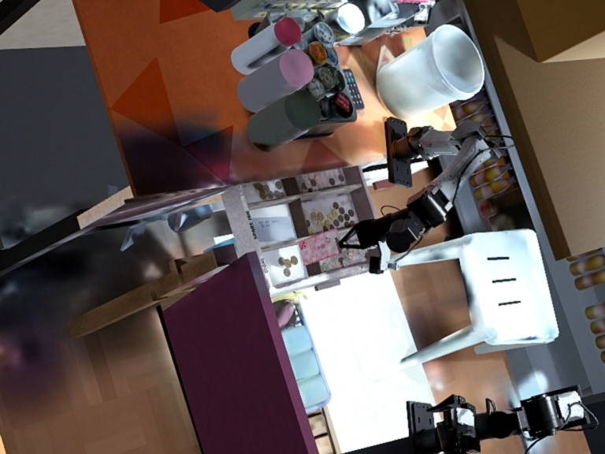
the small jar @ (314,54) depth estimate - 3.0m
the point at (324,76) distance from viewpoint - 3.0m
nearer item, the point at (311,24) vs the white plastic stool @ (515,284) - The point at (311,24)
